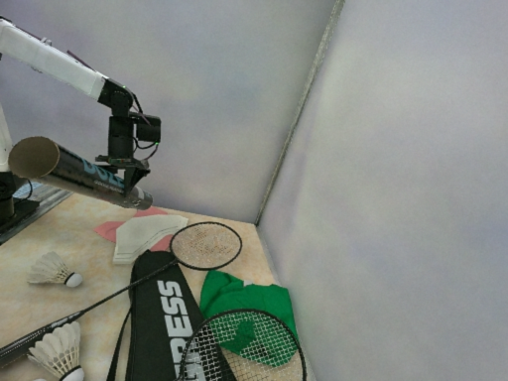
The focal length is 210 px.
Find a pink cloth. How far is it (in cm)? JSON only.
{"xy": [110, 233], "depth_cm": 62.7}
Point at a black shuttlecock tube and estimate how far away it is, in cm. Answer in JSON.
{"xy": [28, 160], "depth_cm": 32.7}
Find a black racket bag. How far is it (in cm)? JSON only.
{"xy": [172, 324], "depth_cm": 42.5}
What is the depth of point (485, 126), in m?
0.28
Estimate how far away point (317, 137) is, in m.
0.68
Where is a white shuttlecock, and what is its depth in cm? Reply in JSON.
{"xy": [45, 266], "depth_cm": 42.9}
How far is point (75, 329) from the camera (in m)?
0.35
